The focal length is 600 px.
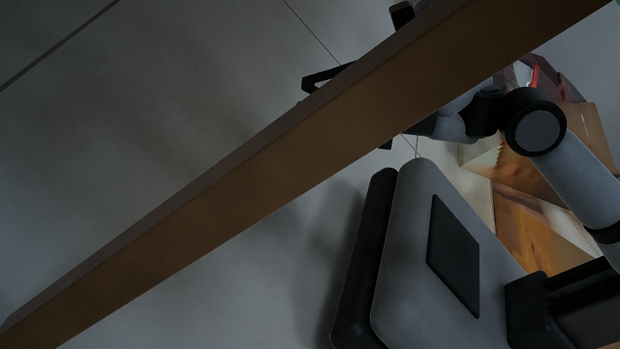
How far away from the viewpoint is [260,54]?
52.11 inches

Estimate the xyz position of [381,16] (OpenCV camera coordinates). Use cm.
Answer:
(24.8, -54.4, 207.9)

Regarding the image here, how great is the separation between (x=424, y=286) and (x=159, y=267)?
560mm

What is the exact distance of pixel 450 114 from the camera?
638 millimetres

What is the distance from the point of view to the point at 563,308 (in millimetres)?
1051

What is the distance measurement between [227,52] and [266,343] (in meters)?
0.599

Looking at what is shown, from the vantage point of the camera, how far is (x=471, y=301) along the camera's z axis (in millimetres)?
1035

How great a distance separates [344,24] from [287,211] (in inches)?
33.65

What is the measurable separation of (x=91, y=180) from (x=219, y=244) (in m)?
0.423

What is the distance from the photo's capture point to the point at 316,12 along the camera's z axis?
65.69 inches

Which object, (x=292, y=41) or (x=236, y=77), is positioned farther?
(x=292, y=41)

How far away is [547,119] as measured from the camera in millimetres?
621

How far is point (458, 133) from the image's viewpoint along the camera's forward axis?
65.7 cm

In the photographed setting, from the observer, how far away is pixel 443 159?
186.3 centimetres

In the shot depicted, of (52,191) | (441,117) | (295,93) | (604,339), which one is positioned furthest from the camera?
(295,93)

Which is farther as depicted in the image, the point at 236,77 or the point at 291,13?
the point at 291,13

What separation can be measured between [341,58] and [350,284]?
0.805 m

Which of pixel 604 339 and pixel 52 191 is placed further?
pixel 604 339

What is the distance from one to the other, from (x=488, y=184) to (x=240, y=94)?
3.860ft

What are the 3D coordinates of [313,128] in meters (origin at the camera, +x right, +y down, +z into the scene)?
(0.002, -0.029, 0.384)

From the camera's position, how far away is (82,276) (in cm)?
52.2

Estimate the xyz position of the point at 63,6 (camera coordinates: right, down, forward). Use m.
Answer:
(-0.381, -0.260, 0.937)

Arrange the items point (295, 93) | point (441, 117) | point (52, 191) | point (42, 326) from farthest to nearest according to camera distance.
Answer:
point (295, 93) > point (52, 191) > point (441, 117) > point (42, 326)
